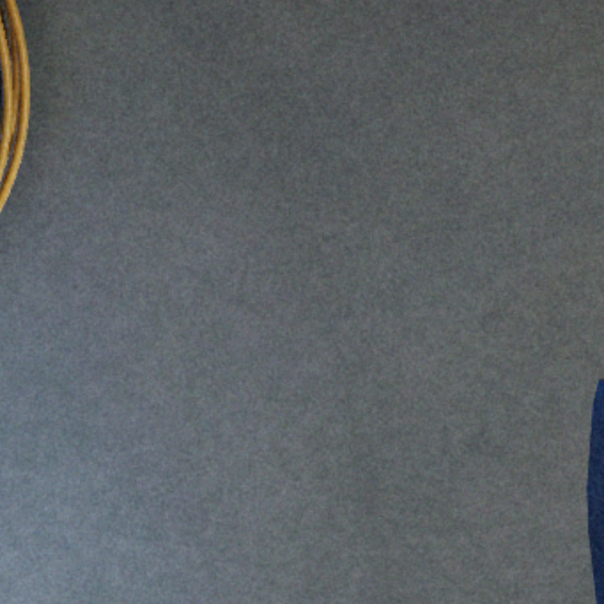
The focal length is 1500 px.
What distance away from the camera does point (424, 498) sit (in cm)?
34.8

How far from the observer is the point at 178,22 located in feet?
0.958

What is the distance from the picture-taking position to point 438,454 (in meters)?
0.342

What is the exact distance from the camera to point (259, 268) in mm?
317

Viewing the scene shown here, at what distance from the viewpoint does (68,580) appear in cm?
34.9

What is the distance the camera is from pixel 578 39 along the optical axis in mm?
297

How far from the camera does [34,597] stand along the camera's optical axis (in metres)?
0.350

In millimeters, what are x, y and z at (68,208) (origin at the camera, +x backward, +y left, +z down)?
(-309, 48, -19)

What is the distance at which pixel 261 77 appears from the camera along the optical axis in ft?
0.978

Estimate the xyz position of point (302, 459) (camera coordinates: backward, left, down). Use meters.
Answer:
(-0.341, 0.000, 0.036)

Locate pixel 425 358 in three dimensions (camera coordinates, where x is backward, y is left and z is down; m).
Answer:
(-0.330, -0.027, 0.013)

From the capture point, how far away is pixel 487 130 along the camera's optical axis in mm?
305

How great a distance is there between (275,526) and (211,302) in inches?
2.40
